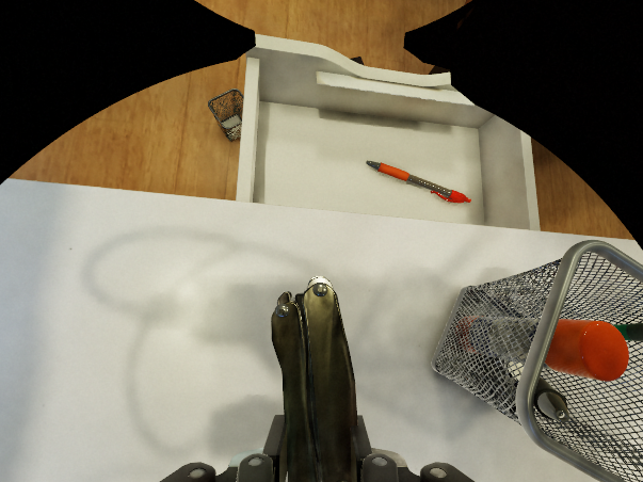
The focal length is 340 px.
camera range to the grey pen seen at (430, 186) (cm): 42.6
camera range to the spot at (336, 342) (cm): 15.2
camera range to the mesh bin seen at (548, 322) (cm): 14.9
camera range to the spot at (568, 467) (cm): 25.3
camera range to the mesh pen holder seen at (231, 124) (cm): 102.9
camera range to the spot at (621, 326) (cm): 19.7
